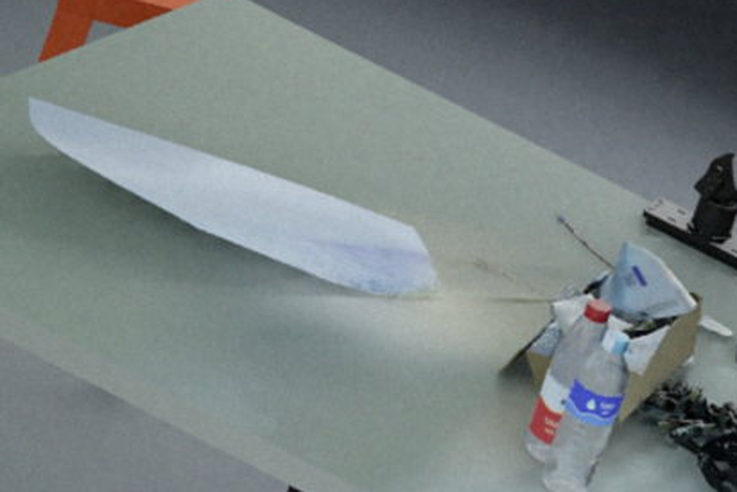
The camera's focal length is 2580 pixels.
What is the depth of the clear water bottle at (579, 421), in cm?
313.6
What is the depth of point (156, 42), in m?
3.937
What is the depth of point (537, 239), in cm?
374.9
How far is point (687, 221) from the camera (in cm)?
390.5
